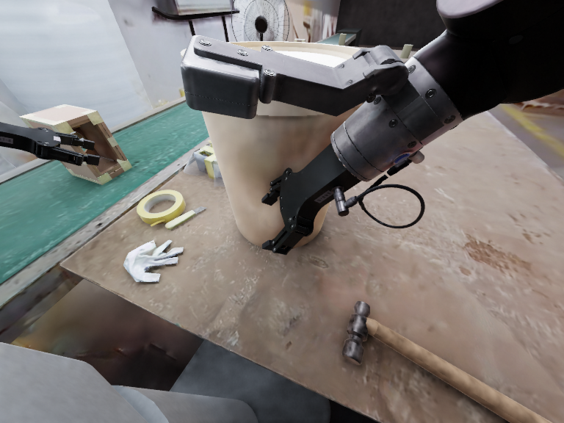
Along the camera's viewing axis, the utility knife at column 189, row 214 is 0.511 metres out.
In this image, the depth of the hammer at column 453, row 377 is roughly 0.272 metres.
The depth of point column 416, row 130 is 0.129 metres.
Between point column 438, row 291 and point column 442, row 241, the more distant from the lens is point column 442, row 241.
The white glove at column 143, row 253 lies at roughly 0.417 metres from the camera.
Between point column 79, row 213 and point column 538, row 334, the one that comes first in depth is point column 538, row 334.
